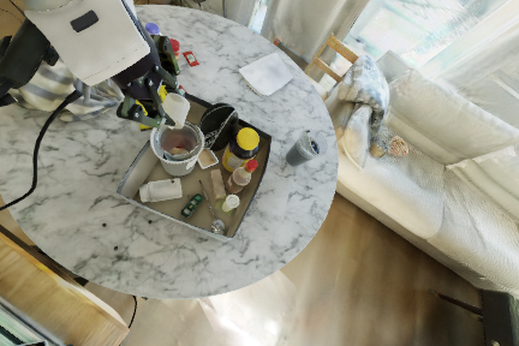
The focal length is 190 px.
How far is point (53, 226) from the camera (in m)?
0.441
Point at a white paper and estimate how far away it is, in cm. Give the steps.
Position in the image: (270, 66)
Edges: (257, 60), (276, 91)
Size in pixels = sqrt((276 - 257)^2 + (91 - 60)^2) = 36 px
True size ≈ 15.5 cm
Distance from the camera = focal length * true size / size in pixels = 190 * 15.5 / 36 = 81.8 cm
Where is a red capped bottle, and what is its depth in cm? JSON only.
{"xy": [239, 177], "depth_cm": 48.9}
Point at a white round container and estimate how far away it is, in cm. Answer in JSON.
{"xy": [183, 166], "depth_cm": 47.4}
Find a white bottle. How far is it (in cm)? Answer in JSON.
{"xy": [166, 189], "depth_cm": 48.5}
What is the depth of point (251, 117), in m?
0.703
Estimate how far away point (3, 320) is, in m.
0.367
